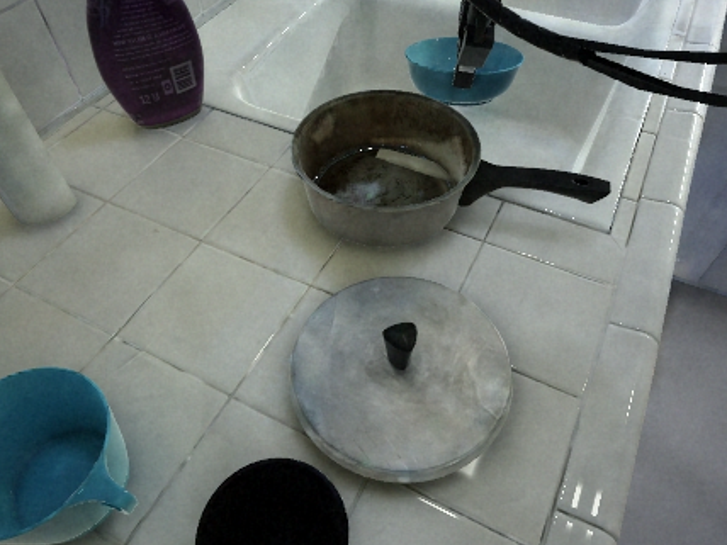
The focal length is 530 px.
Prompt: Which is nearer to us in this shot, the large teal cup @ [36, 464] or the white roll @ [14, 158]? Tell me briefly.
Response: It looks like the large teal cup is nearer.

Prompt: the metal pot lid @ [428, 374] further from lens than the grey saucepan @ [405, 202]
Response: No

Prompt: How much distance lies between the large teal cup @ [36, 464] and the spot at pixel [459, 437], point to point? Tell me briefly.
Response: The distance is about 10.8 in.

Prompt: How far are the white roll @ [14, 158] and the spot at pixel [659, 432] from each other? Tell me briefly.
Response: Best guess: 55.9 in.

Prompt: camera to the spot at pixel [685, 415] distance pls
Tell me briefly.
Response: I'd estimate 52.4 in.

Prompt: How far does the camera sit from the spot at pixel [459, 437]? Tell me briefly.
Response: The camera is 13.1 in from the spot at pixel [459, 437].

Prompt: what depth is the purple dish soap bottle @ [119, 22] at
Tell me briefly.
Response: 19.0 in from the camera.

